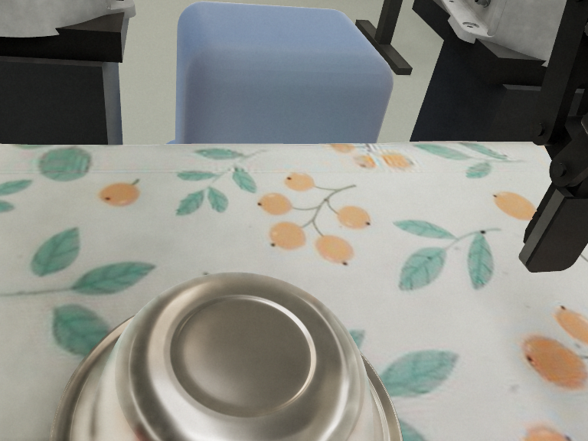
the spot at pixel [547, 6] depth (from camera) (m): 0.48
distance from the spot at pixel [163, 377] to the spot at pixel [86, 18] (m): 0.36
the spot at pixel [177, 344] z distance from camera (m): 0.17
Distance (the spot at pixel [547, 6], the spot at pixel [272, 408]) (m): 0.47
how much farther the spot at pixel [86, 18] is than the spot at pixel [153, 417] (m): 0.27
measured depth of the spot at pixel [272, 408] (m): 0.16
the spot at pixel [163, 377] z-depth (m): 0.16
